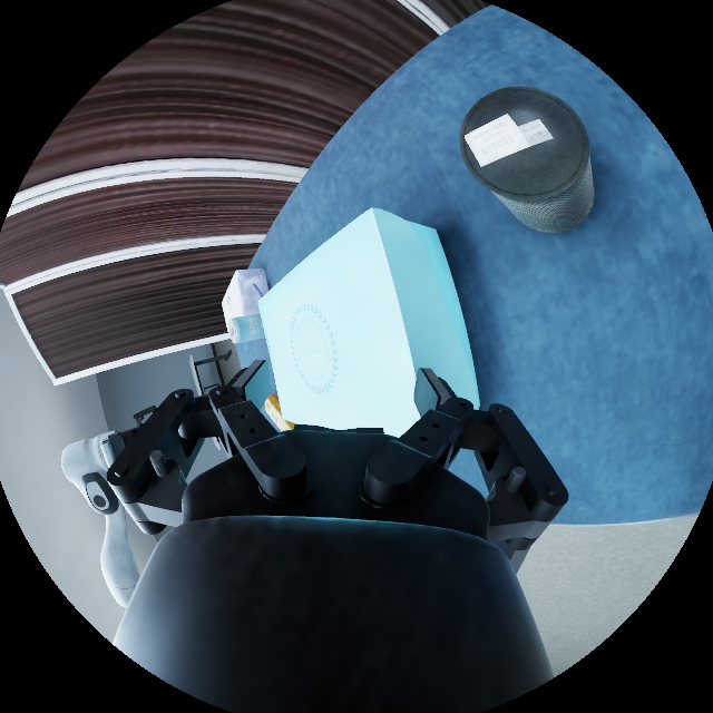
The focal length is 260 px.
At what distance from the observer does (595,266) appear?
141mm

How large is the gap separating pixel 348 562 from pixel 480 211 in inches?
10.89

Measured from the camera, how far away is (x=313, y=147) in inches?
18.57

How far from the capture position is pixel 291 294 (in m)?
0.311

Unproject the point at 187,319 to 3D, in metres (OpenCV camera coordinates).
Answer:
(-0.818, -0.181, 1.070)

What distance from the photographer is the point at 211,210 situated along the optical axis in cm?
60.8

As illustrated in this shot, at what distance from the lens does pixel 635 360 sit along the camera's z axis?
0.127 metres

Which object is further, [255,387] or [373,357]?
[373,357]

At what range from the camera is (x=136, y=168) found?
279mm

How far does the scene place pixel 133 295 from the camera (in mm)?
781

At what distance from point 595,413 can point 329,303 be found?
28.3 centimetres

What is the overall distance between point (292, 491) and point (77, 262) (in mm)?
1144

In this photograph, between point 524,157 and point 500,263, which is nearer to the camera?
point 524,157

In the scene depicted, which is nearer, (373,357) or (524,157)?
(524,157)

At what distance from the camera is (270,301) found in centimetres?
36.8

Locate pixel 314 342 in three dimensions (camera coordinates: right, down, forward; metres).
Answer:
(-0.047, -0.016, 0.292)

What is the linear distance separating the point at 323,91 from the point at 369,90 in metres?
0.109

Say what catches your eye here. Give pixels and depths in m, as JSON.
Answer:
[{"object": "black cylinder", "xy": [511, 150], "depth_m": 0.096}]
